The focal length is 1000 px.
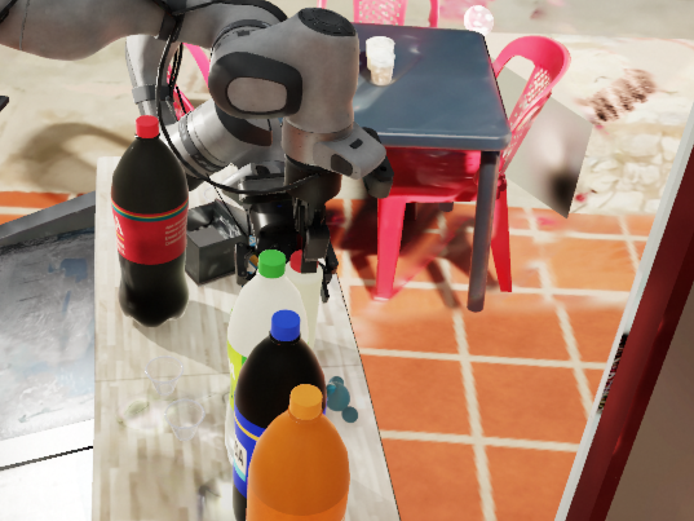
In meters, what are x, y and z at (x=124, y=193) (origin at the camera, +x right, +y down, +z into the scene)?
(-0.297, -0.090, 1.321)

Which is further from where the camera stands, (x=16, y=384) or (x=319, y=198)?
(x=16, y=384)

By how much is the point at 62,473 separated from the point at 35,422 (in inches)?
4.81

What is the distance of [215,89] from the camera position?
1.169m

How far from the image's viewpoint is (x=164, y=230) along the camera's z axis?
135.5 cm

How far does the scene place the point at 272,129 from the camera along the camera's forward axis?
1.532 meters

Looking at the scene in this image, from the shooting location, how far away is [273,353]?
3.363ft

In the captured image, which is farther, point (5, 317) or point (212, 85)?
point (5, 317)

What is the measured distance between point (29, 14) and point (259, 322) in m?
0.425

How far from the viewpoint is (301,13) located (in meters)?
1.158

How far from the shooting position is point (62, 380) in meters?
1.543

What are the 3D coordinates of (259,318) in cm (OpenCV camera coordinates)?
(-9.8, 6.5, 110.4)

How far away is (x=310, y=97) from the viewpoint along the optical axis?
3.860 ft

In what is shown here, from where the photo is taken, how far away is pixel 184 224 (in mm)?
1386

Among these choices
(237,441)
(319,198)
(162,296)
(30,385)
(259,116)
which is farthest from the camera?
(30,385)

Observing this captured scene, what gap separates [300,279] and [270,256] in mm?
277

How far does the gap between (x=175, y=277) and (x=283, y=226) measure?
174mm
